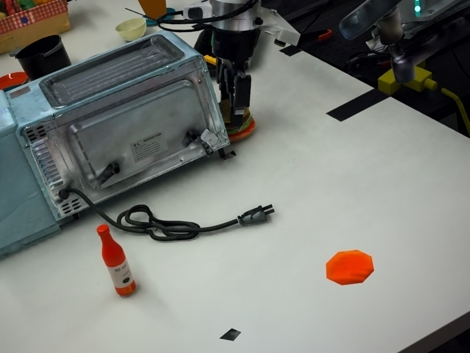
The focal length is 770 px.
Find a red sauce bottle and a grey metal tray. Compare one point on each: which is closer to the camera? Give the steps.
Red sauce bottle: pixel (127, 285), depth: about 109.4 cm
Grey metal tray: pixel (59, 94), depth: about 127.7 cm
Depths: 109.4 < 127.7
Closer: red sauce bottle
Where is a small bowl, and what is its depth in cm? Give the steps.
Pixel: (129, 28)
Edges: (117, 33), (146, 26)
Size in pixels = sqrt((146 - 117)^2 + (33 - 26)^2) = 30 px
True size: about 7.5 cm
Distance from the camera = focal length * true size / size in pixels = 770 * 7.5 / 30 = 192.5 cm
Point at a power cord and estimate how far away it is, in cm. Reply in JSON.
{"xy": [202, 229], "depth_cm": 117.7}
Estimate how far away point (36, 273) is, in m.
1.211
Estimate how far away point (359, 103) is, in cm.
140.6
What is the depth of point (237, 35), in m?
1.298
